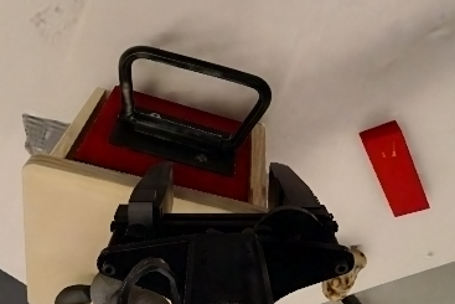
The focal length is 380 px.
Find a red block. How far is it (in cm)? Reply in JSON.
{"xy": [397, 169], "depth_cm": 30.5}
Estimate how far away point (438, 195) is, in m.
0.335
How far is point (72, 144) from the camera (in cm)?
24.4
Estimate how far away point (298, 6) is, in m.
0.258
